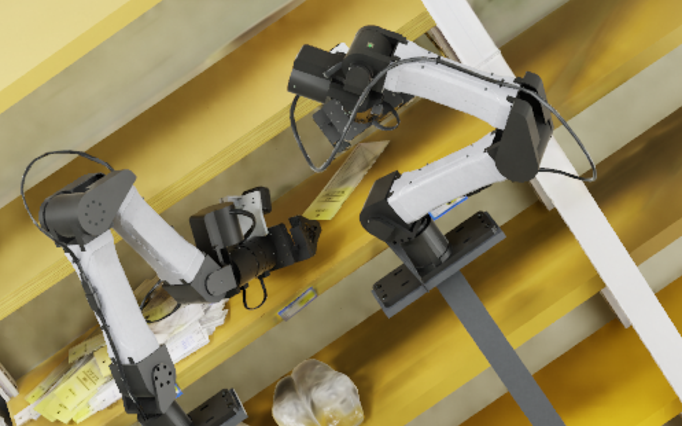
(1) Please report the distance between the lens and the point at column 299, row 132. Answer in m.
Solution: about 4.40 m
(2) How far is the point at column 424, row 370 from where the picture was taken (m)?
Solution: about 4.31 m
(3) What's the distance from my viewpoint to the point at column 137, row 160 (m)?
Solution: about 4.16 m
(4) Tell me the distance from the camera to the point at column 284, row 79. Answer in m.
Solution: about 4.10 m
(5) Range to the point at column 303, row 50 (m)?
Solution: about 3.78 m
